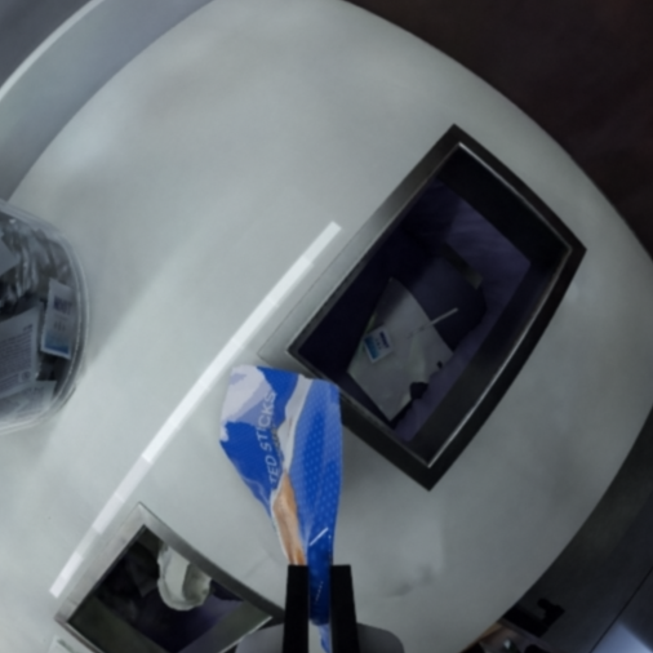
**Question:** Between the point at (x=381, y=44) and the blue snack bag @ (x=265, y=421), how far is it? In inches, please. Leave out the unit.
**Answer:** 15.6

**Question:** Can you tell me whether the flat paper sheet @ (x=417, y=351) or the blue snack bag @ (x=265, y=421) is closer to the camera?
**Answer:** blue snack bag

**Question:** what depth is the point at (x=305, y=116) at
In inches, please. Leave out the unit.
**Answer:** 11.4

**Question:** Is the point at (x=636, y=231) in front of the point at (x=26, y=133), as seen from the camera?
**Answer:** nope

**Question:** i need the depth for the point at (x=355, y=573)
In inches, please. Leave out the unit.
**Answer:** 10.4

**Question:** From the camera, how far is the point at (x=90, y=421)? In inches, please. Leave out the unit.
**Answer:** 10.4

